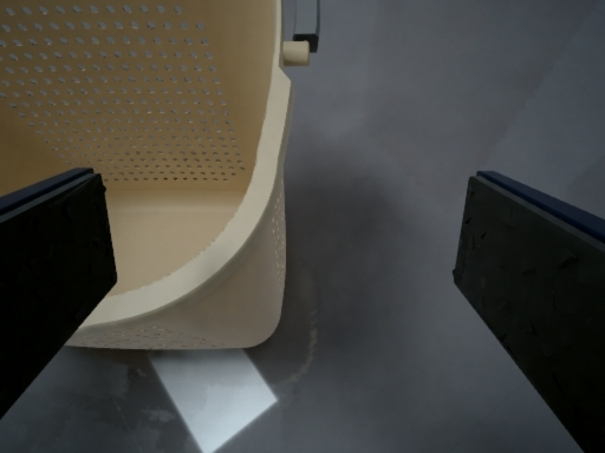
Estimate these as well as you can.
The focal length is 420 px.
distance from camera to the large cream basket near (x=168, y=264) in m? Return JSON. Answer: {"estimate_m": 0.478}
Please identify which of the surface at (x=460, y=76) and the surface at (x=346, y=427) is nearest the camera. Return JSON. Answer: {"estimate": "surface at (x=346, y=427)"}
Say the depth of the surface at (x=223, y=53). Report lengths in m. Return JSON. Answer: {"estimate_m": 0.305}
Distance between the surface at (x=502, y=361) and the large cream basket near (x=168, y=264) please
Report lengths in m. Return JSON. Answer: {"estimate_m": 0.374}
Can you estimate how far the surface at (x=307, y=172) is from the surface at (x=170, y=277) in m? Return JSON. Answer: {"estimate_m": 0.398}
